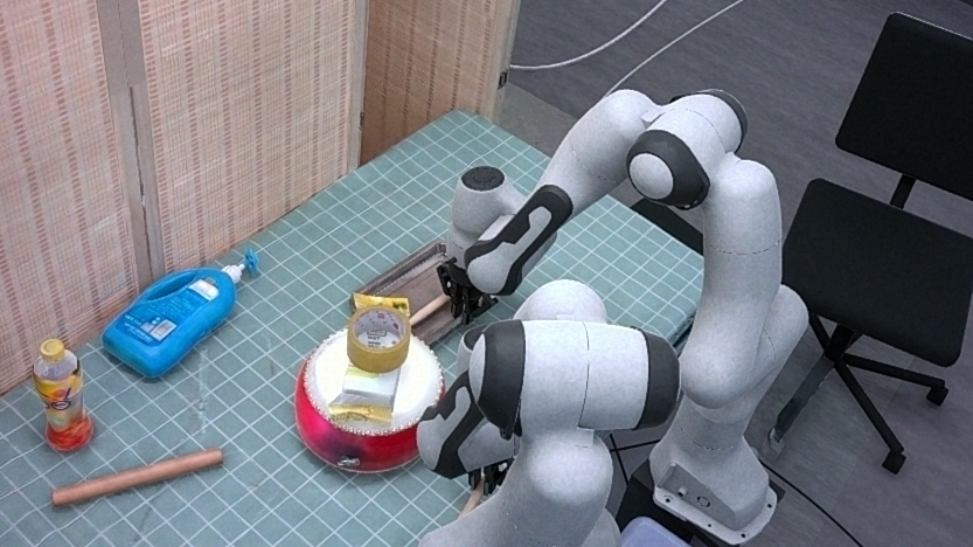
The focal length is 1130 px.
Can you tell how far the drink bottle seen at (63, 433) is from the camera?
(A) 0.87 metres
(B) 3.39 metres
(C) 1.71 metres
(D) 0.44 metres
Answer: C
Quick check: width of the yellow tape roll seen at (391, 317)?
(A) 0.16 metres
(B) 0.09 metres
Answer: B
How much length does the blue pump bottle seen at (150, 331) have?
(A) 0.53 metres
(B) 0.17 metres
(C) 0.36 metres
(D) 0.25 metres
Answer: D
